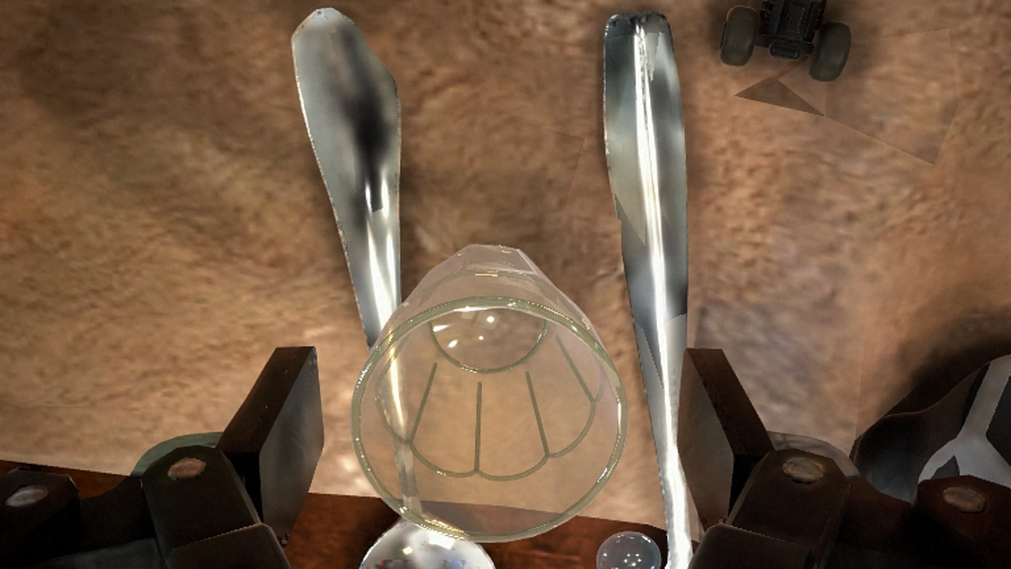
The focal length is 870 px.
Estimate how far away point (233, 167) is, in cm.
20.5
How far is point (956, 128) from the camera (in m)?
0.18
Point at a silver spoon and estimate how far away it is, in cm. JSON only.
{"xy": [362, 145], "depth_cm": 19.8}
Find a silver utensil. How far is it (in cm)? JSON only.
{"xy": [648, 264], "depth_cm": 21.2}
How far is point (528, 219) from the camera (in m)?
0.21
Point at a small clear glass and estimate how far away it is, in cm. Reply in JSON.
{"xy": [490, 430], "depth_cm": 19.7}
